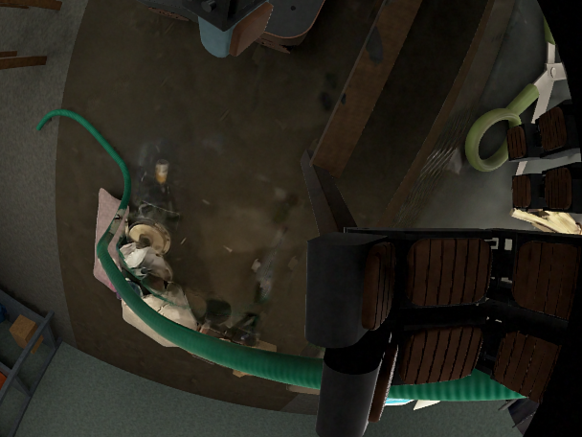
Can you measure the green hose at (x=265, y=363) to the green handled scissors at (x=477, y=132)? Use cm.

23.9 cm.

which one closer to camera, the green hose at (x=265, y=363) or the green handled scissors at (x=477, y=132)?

The green handled scissors.

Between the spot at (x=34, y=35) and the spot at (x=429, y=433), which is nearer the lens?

The spot at (x=34, y=35).

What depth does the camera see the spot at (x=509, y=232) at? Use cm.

6.2 cm.

